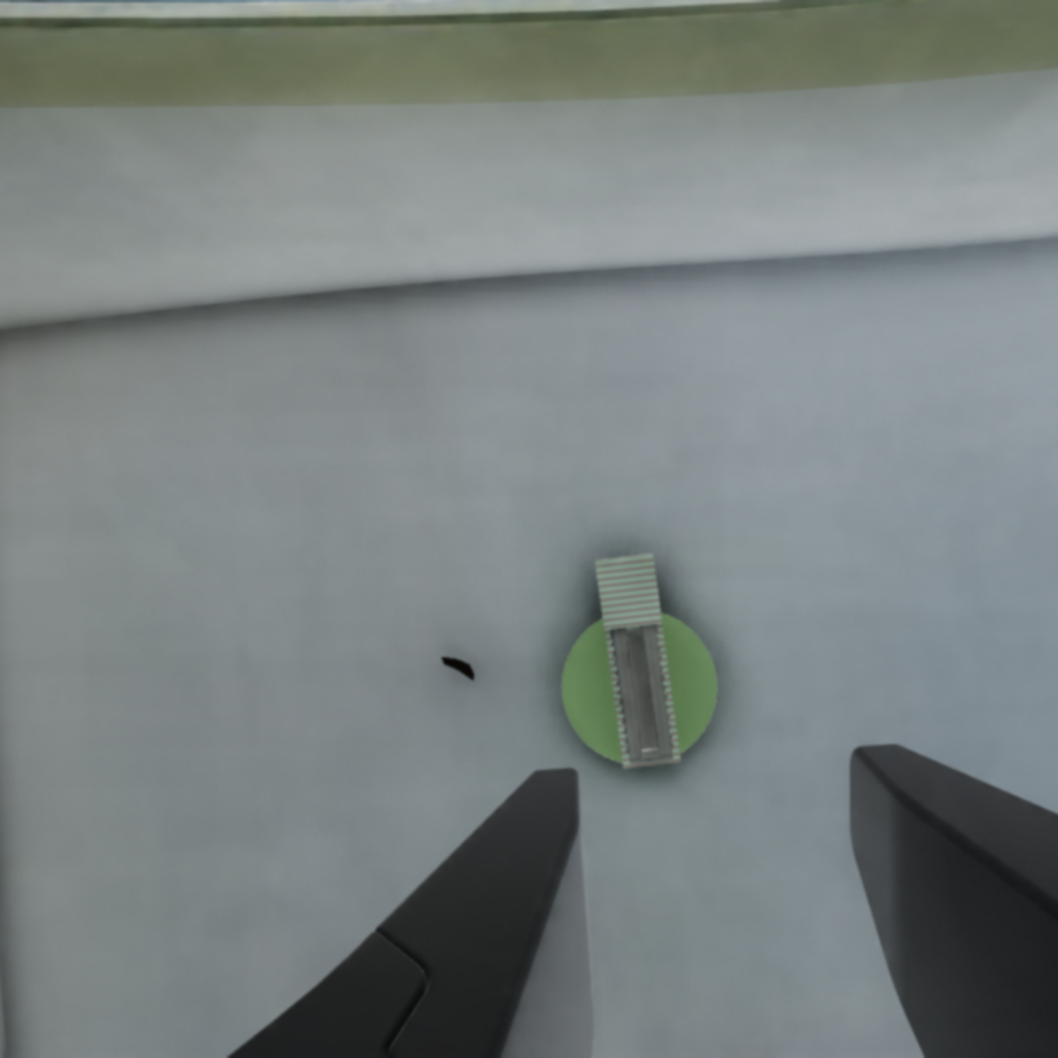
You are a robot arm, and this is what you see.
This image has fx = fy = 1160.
0.06 m: is the green hair clip @ (630,679) wider than that?
A. Yes
B. No
=> B.
Along the viewing direction, how far away is the green hair clip @ (630,679)?
A. 0.09 m
B. 0.19 m
C. 0.40 m
=> B.
